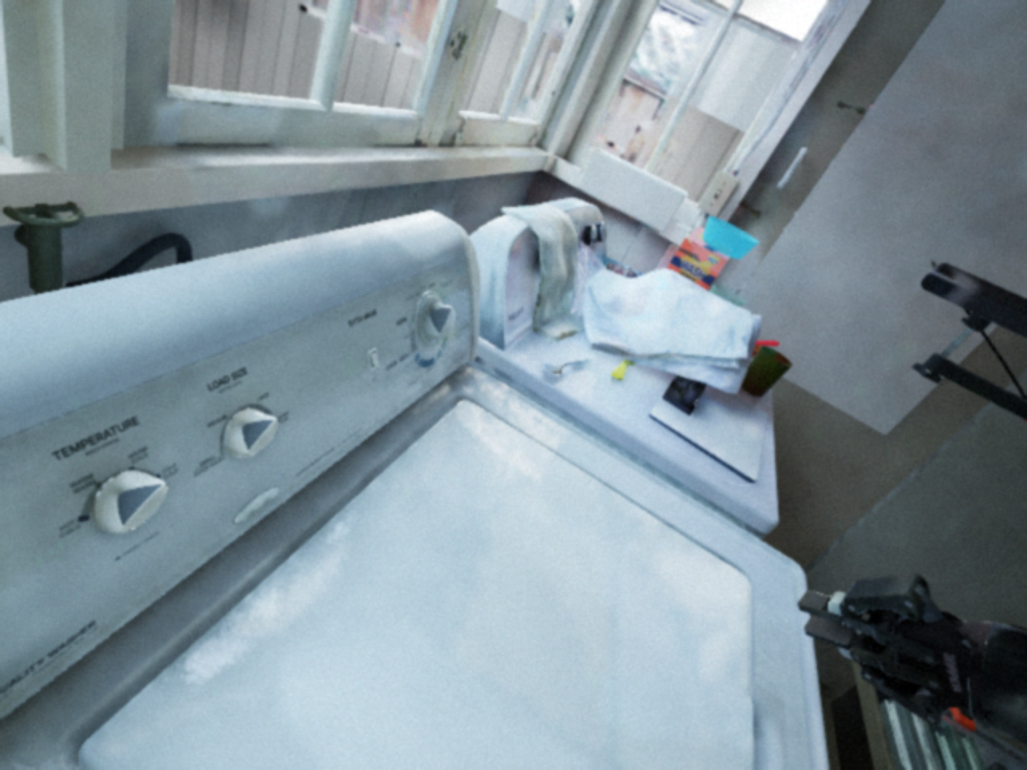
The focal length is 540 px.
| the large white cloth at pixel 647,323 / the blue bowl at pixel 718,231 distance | 274 millimetres |
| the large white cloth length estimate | 343 millimetres |
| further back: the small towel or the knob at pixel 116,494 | the small towel |
